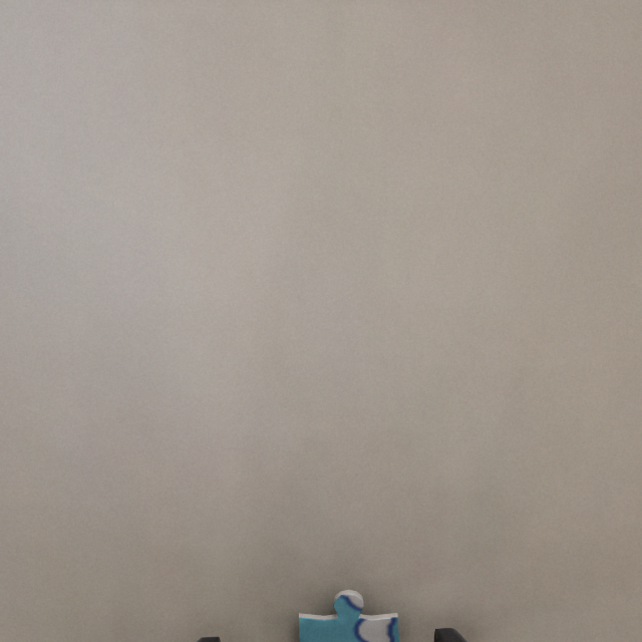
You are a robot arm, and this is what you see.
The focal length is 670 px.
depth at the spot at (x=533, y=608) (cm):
11
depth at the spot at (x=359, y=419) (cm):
10
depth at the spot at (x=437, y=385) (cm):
10
